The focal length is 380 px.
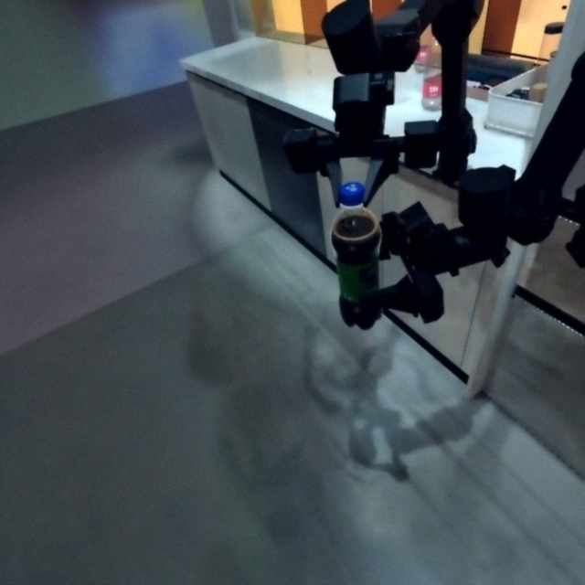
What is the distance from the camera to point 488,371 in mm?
1325

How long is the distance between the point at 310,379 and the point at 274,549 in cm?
60.2

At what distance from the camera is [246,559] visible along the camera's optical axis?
1154 mm

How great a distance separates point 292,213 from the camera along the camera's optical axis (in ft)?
6.83

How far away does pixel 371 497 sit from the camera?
4.006ft

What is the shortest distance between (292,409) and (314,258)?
92.0 cm

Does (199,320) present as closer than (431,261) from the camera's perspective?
No

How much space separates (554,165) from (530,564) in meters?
1.10

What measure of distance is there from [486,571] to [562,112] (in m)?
1.15

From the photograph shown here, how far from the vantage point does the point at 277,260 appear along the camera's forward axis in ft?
7.13

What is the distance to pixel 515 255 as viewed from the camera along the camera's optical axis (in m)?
0.96

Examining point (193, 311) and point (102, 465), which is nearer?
point (102, 465)

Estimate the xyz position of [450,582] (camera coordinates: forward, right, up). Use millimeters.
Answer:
(1040, 426, -785)

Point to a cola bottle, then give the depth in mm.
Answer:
(355, 262), 502 mm

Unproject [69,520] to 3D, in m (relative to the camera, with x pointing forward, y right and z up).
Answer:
(1.321, -0.768, -0.784)

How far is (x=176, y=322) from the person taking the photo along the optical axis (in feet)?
6.38

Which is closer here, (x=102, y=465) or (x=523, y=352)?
(x=523, y=352)

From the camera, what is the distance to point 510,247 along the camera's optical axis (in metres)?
0.93
